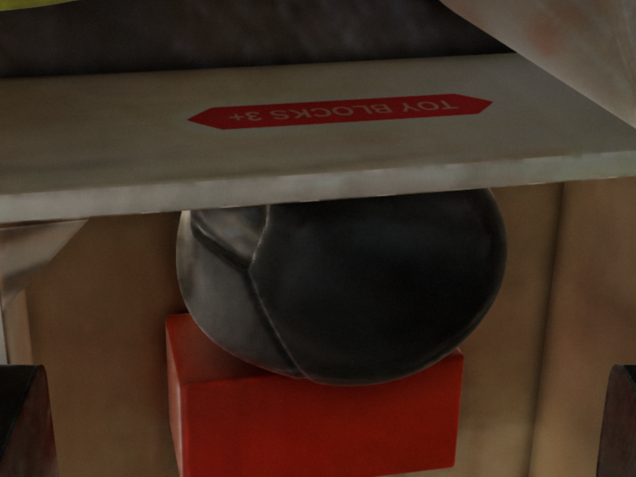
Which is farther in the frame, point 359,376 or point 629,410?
point 359,376

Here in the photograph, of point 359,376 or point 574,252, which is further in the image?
point 574,252

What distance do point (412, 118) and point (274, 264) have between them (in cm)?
3.7

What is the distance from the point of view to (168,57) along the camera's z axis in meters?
0.21

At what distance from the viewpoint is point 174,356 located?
21.7cm

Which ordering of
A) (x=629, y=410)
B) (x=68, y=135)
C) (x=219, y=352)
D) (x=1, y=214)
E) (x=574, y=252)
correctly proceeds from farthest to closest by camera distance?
(x=574, y=252) > (x=219, y=352) > (x=68, y=135) > (x=1, y=214) > (x=629, y=410)

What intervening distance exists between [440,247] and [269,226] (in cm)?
3.1

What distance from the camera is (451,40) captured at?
225 mm

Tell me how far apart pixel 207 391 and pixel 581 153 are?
0.283 feet

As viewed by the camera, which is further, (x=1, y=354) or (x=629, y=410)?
(x=1, y=354)

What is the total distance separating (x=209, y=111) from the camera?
18.8 centimetres

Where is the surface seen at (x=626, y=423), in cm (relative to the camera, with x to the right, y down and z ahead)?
(3.8, 2.3, 13.1)

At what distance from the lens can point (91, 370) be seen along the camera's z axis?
233mm

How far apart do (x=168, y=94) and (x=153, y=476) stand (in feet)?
0.33

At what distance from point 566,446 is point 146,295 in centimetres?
10.6

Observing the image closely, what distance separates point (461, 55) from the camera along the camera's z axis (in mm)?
227

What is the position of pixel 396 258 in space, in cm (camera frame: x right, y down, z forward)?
(1.3, 0.3, 17.5)

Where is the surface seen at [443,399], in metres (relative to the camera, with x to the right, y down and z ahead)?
(0.026, 0.034, 0.223)

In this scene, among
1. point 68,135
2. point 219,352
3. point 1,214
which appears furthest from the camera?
point 219,352

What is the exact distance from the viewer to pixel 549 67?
16.0 centimetres

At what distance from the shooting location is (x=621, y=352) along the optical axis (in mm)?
223

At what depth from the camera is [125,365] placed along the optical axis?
23.5cm

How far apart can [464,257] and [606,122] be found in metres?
0.04
